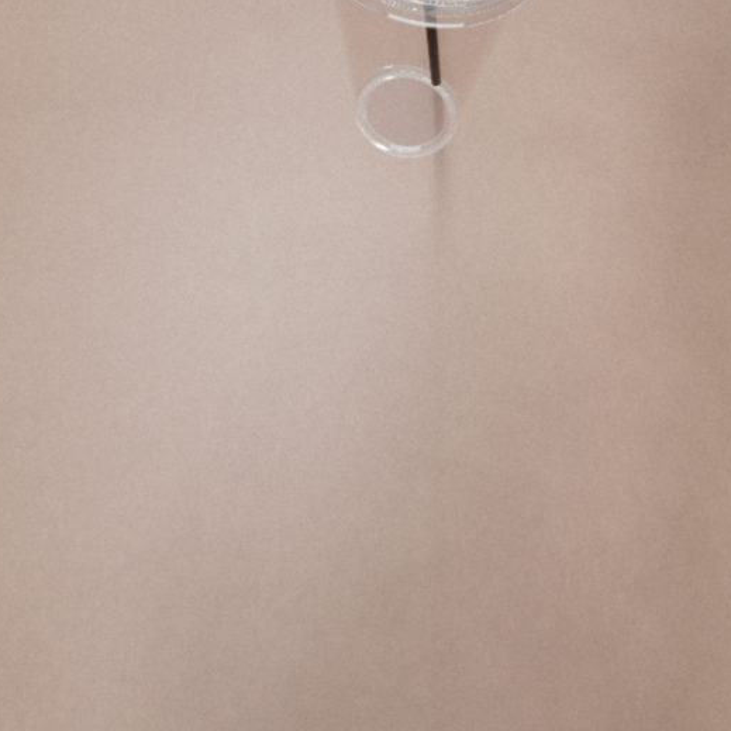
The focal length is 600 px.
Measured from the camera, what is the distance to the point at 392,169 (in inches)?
13.23

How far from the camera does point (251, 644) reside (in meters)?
0.30

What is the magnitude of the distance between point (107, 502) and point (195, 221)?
0.14 metres

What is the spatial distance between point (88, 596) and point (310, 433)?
0.11 m

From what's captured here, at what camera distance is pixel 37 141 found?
13.32 inches

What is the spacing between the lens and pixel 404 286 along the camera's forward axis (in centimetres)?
32.5

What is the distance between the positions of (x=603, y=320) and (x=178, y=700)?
25.7 centimetres

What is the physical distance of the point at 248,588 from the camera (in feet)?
0.99

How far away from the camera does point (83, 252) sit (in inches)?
12.92

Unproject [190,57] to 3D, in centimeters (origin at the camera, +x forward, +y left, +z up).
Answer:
(34.8, 10.1, 18.7)

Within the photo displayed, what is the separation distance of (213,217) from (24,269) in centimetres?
8.9

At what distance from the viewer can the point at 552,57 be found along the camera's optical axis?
35.0 centimetres

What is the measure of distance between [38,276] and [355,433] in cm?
17.4

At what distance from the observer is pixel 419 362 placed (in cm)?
31.8

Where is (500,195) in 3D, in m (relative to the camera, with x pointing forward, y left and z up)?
(0.333, -0.082, 0.104)

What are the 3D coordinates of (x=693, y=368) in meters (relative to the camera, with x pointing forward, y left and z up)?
(0.316, -0.186, 0.000)

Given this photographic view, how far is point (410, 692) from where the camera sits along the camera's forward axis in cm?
29.5

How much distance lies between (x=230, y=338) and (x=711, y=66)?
36.2cm
